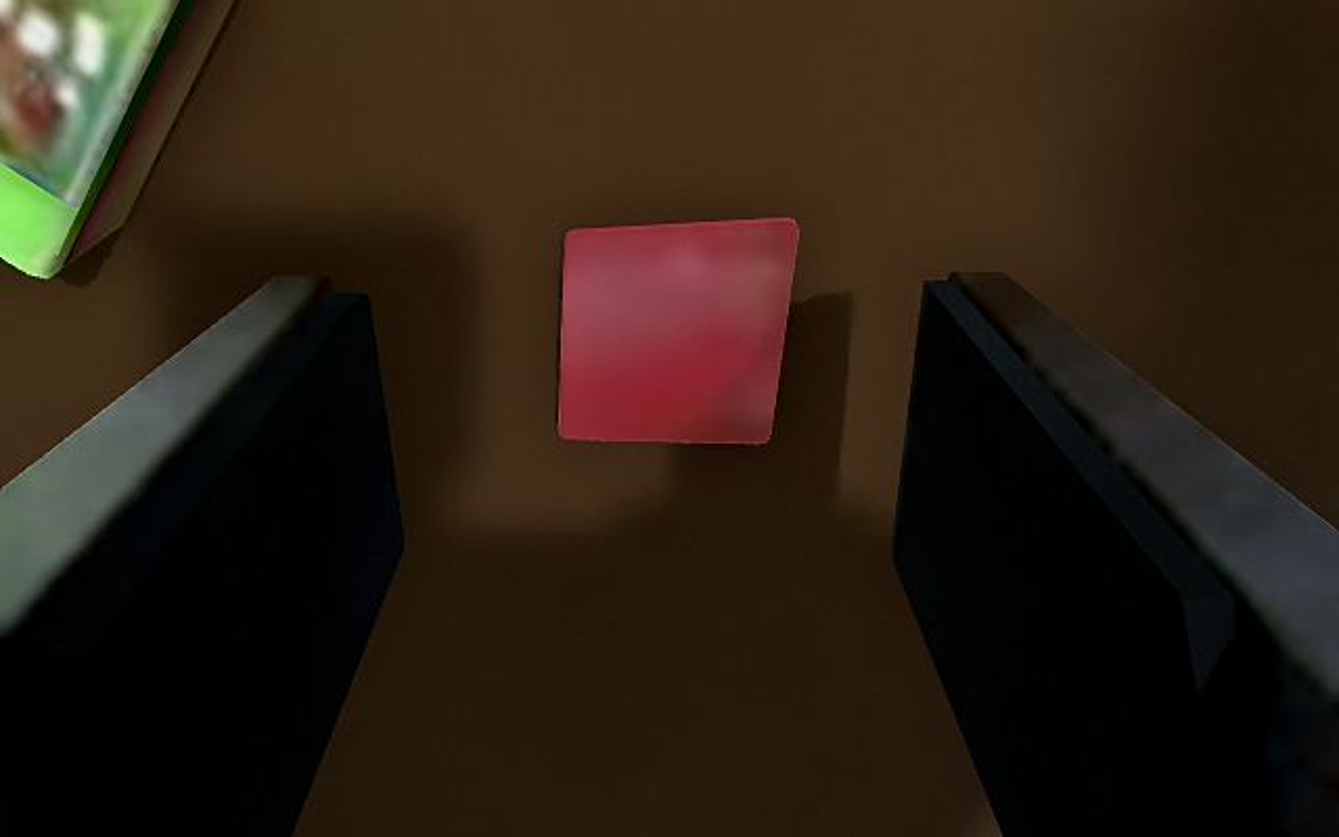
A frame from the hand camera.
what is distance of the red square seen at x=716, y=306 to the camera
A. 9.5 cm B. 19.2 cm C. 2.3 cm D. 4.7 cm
A. 9.5 cm
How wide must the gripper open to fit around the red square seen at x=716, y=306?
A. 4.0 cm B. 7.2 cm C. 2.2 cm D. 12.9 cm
C. 2.2 cm
